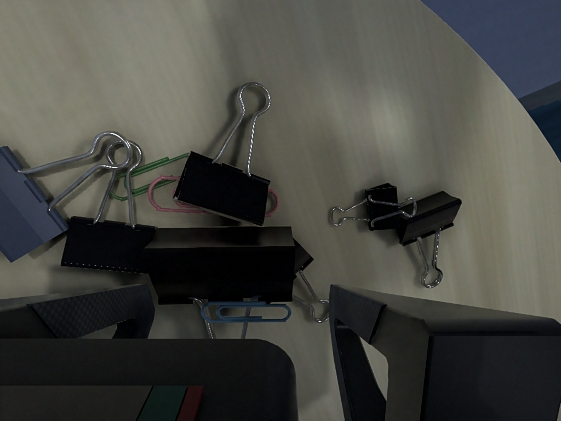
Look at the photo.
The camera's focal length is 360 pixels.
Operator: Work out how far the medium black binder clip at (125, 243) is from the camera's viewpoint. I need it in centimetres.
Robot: Its depth is about 12.9 cm.
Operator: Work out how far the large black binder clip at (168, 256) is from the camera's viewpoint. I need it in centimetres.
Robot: Its depth is about 12.0 cm.
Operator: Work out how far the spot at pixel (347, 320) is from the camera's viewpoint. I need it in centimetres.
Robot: Its depth is about 9.7 cm.
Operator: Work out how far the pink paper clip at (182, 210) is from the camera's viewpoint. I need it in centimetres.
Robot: Its depth is about 13.8 cm.
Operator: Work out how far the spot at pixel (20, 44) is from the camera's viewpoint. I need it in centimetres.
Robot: Its depth is about 11.5 cm.
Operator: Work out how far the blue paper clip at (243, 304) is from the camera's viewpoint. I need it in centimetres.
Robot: Its depth is about 13.5 cm.
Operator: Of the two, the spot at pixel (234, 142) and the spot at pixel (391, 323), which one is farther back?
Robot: It's the spot at pixel (234, 142).
